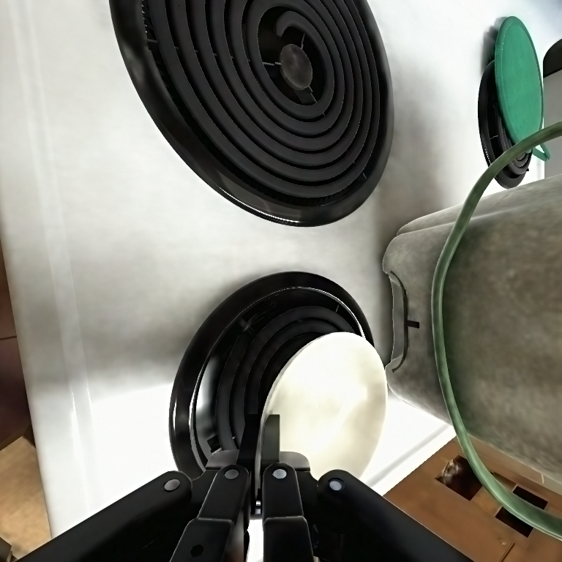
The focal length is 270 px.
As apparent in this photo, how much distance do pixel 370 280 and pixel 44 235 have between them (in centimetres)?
24.6

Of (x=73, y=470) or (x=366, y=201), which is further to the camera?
(x=366, y=201)

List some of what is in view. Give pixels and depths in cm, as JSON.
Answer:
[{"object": "grey bin", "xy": [448, 286], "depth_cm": 21.9}, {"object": "green round mat", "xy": [516, 63], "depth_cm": 39.6}]

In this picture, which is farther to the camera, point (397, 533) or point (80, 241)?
point (80, 241)

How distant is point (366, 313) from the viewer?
265 mm

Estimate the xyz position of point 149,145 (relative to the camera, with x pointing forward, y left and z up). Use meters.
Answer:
(0.161, 0.079, 0.081)

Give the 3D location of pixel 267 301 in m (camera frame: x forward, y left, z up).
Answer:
(0.215, 0.011, -0.016)

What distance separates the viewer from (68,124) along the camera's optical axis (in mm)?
141

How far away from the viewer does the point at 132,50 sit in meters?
0.15

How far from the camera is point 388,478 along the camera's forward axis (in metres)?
0.28

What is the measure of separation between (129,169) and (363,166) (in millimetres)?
191

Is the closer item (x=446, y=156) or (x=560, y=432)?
(x=560, y=432)

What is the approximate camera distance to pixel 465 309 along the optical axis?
8.24 inches

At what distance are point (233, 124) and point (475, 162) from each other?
0.37 metres

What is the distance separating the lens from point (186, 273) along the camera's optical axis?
17.4 centimetres

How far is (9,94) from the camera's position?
0.12 metres

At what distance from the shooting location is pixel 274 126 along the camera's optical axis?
7.59 inches

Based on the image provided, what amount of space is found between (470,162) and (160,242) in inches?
16.35
